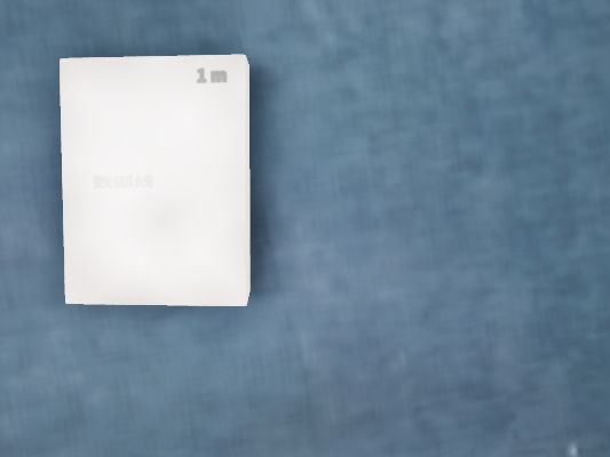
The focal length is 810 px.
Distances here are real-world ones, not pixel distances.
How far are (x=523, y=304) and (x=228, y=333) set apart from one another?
100 mm

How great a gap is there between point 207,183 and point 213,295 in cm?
3.4

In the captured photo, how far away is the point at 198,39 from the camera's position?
26.1cm

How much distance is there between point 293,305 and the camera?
0.888 feet

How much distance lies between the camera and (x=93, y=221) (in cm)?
24.0

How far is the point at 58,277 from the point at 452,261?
13.1 centimetres

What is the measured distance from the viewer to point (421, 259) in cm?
27.0

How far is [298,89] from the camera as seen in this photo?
10.38 inches

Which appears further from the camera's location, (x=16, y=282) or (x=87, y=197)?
(x=16, y=282)

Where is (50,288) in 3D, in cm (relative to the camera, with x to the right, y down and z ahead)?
(-8.4, 2.0, 26.8)

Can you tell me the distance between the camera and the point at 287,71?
263 mm

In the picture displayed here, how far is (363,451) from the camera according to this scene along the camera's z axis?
0.906ft

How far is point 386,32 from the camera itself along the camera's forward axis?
26.3 cm

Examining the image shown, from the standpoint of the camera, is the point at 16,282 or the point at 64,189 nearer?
the point at 64,189

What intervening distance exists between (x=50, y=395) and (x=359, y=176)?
0.417ft

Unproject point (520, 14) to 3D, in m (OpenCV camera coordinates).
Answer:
(0.070, -0.070, 0.263)
